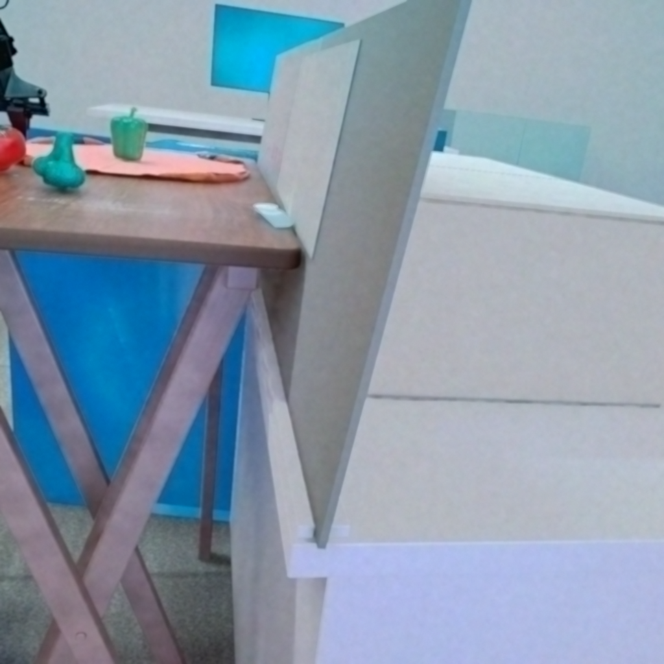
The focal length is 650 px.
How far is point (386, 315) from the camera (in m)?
0.303
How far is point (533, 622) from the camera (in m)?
0.412
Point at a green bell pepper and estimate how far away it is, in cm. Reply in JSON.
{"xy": [122, 126], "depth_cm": 83.8}
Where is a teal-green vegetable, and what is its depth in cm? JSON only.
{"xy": [49, 167], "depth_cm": 59.0}
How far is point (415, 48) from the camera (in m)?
0.309
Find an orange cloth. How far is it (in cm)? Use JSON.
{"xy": [220, 167], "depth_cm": 91.7}
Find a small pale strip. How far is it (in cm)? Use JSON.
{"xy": [275, 218], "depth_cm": 59.4}
